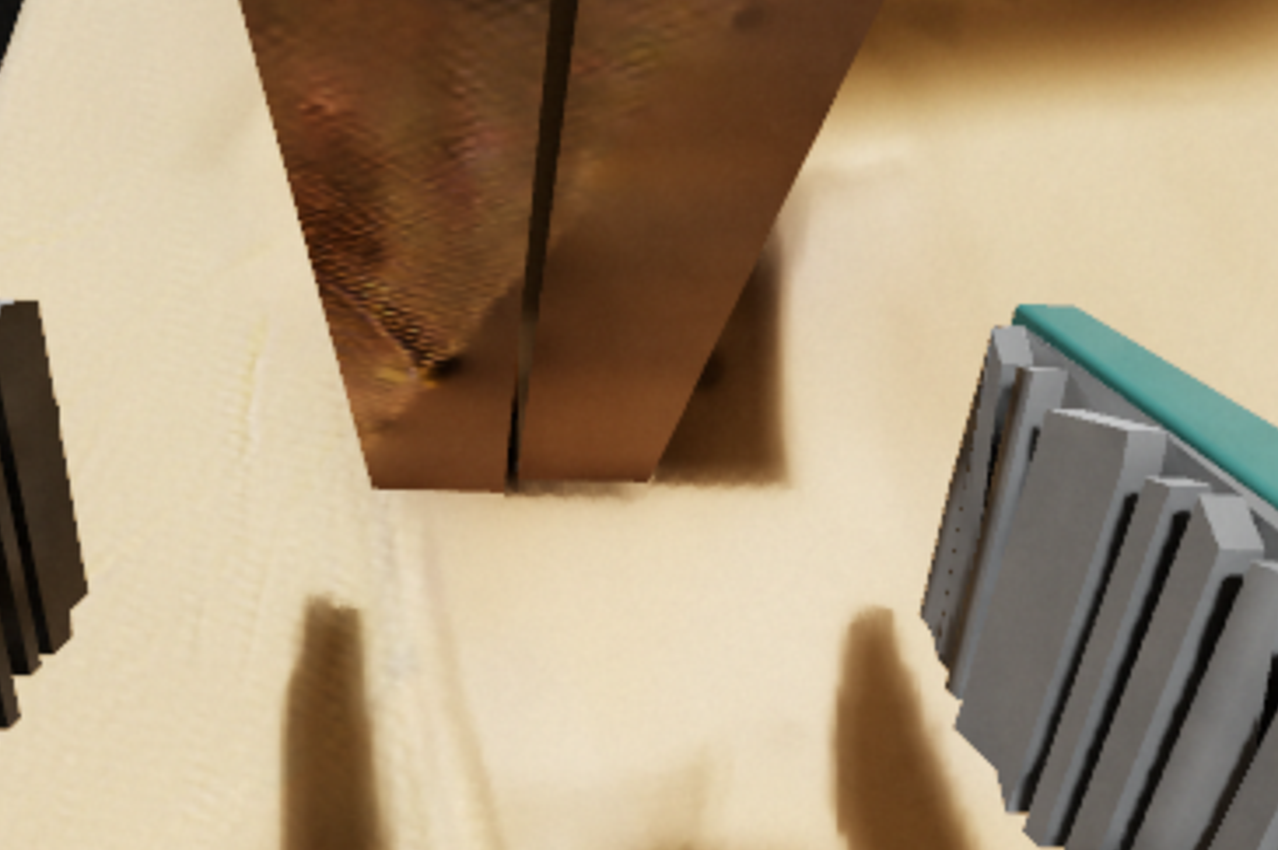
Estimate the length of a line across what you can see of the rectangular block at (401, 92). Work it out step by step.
Physical span ≈ 1.9 cm
Endpoints: (263, 90), (542, 95)
Span in pixels = sqrt((542 - 263)^2 + (95 - 90)^2) = 279 px
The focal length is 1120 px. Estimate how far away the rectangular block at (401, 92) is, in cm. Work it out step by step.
Distance = focal length * physical span / span in pixels = 1120 * 1.9 / 279 = 7.6 cm
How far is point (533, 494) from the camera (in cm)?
16.1
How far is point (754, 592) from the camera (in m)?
0.158
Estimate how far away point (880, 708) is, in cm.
15.4
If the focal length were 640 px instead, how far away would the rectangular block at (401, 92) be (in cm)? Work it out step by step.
Distance = focal length * physical span / span in pixels = 640 * 1.9 / 279 = 4.4 cm
